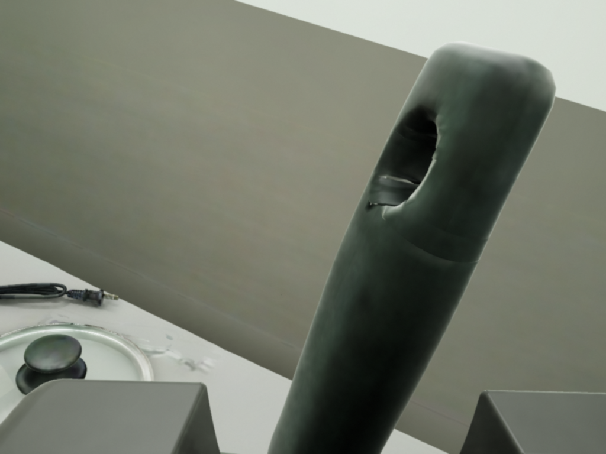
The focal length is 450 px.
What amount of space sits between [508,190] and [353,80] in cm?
74.1

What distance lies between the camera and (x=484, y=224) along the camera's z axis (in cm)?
6.5

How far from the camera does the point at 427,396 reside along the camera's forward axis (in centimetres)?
92.5

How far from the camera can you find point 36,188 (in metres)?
1.09

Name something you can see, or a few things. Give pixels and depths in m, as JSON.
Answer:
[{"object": "dark soup pot", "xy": [458, 101], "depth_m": 0.066}]

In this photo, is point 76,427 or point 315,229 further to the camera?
point 315,229

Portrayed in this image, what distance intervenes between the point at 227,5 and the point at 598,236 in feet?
2.42

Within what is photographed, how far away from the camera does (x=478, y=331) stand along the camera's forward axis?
0.84m

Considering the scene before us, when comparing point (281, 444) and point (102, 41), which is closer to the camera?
point (281, 444)

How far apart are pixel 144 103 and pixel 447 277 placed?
0.94 m

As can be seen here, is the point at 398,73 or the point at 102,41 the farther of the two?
the point at 102,41

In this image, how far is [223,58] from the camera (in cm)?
82.2

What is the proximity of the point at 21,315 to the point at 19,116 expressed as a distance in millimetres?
687

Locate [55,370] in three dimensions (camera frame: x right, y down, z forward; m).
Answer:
(-0.227, 0.131, 0.408)

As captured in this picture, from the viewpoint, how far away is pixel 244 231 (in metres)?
0.93

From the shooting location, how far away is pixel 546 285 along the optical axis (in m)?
0.77

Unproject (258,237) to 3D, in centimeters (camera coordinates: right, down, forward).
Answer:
(-9.2, 2.3, 92.8)

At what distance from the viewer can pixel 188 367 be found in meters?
0.53
